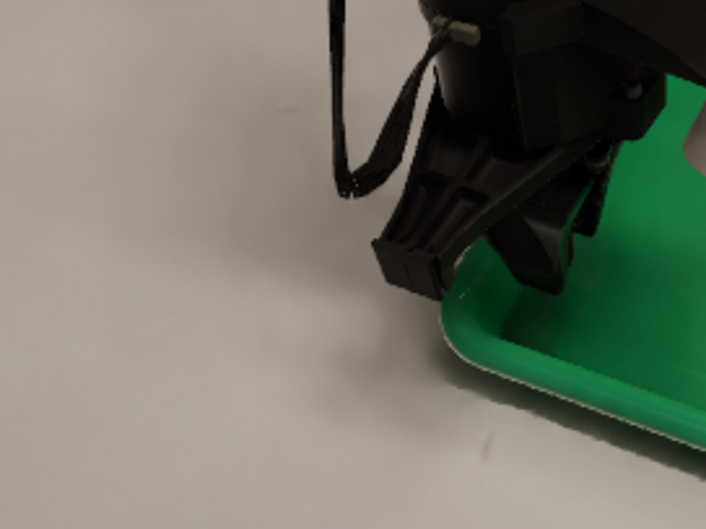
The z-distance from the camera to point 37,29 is 608 mm.
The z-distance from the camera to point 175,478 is 404 mm.
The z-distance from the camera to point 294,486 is 388 mm.
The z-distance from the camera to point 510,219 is 355 mm.
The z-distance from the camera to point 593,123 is 299 mm.
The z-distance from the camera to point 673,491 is 344 mm.
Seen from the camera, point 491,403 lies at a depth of 387 mm.
